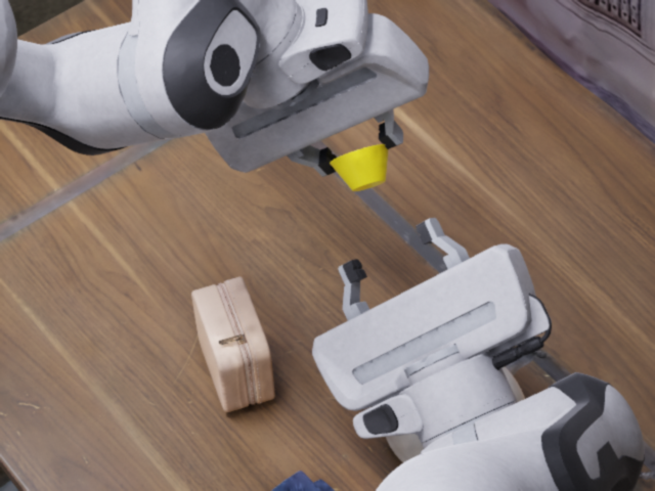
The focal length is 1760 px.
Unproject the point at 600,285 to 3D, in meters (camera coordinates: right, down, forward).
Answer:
(0.273, 0.040, 1.761)

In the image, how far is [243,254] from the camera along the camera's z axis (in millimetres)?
1787

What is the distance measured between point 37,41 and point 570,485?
100.7 centimetres

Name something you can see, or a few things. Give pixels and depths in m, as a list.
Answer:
- yellow cup [359, 168]: 1.515 m
- pink box [236, 356]: 1.604 m

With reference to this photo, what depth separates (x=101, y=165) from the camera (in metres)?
1.855

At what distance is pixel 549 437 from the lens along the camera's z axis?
1.180 meters

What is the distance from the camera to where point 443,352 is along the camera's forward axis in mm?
1451

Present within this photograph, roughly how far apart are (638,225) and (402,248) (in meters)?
0.243

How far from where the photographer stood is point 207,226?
180.8cm

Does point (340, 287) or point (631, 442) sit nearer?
point (631, 442)

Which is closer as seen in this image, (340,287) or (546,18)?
(340,287)

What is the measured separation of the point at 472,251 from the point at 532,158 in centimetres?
13.8

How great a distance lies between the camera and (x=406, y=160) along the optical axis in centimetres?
185.6

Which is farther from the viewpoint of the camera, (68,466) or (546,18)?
(546,18)

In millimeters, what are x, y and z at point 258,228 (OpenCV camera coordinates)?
(-71, -17, 1806)

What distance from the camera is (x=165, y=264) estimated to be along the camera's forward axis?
1781 millimetres

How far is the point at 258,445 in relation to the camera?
5.444 feet

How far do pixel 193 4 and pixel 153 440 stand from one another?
0.494 metres
